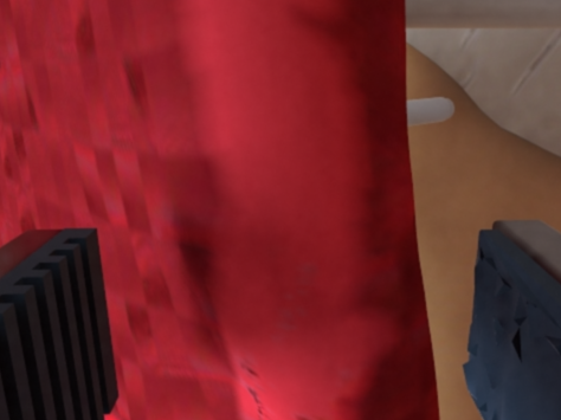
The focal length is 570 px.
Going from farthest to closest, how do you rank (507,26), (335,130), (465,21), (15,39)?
(507,26) → (465,21) → (15,39) → (335,130)

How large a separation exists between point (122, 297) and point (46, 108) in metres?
0.038

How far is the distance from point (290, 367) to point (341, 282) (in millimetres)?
14

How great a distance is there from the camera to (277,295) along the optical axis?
76mm

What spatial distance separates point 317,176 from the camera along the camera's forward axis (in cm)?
7.2

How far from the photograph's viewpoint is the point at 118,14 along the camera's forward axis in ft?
0.241

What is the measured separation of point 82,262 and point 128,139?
21mm

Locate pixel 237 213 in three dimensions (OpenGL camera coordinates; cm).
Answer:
(-0.5, 0.0, -7.3)

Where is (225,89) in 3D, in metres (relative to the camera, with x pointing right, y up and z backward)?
(-0.006, 0.014, -0.066)

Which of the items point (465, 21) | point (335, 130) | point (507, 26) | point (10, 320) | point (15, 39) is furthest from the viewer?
point (507, 26)

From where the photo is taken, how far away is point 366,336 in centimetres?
7.6

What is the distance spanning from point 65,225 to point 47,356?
60mm

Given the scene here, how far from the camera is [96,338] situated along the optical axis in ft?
0.231

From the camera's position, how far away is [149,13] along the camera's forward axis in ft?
0.221

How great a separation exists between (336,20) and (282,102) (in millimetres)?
11

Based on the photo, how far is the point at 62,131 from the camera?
10.2 centimetres

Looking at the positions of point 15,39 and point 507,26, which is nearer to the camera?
point 15,39

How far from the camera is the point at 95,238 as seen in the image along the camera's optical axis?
0.230ft

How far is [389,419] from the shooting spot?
0.077m

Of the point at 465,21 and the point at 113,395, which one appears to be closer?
the point at 113,395

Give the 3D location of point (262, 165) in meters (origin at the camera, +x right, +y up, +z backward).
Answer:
(-0.002, 0.005, -0.070)

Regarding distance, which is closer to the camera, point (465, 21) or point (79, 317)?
point (79, 317)
